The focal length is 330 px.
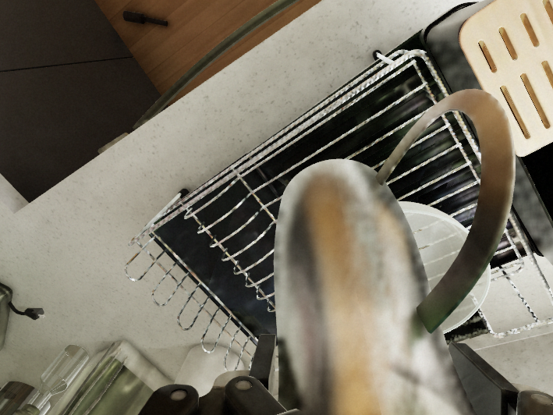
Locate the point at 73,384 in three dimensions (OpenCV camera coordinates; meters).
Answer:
(-0.424, 0.372, 0.703)

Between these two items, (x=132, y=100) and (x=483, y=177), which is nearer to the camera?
(x=483, y=177)

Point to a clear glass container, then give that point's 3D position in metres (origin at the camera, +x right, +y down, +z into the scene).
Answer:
[73, 363], at (-0.452, 0.349, 0.748)

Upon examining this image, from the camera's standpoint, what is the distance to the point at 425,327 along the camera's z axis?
0.114m

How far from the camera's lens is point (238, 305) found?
1.848 feet

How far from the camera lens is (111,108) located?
1.021 meters

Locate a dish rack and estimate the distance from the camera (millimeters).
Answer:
(232,230), 493 millimeters

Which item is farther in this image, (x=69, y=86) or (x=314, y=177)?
(x=69, y=86)

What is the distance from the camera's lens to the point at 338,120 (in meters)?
0.384

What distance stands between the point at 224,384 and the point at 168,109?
43.9cm

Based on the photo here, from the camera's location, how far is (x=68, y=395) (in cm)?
67.7

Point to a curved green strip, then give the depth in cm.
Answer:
(224, 44), 50.0 cm

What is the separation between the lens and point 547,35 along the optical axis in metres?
0.209

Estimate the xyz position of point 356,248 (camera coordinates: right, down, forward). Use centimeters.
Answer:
(3.5, 1.8, 14.1)

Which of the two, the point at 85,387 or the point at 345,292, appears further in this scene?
the point at 85,387

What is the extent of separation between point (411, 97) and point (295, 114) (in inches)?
6.03

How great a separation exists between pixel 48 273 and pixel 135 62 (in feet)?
2.857

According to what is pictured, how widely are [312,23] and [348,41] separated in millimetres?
49

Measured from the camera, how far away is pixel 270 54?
42.0 centimetres

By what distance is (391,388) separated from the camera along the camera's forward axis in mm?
93

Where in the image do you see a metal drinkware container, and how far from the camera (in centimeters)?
(354,341), 10.8 centimeters
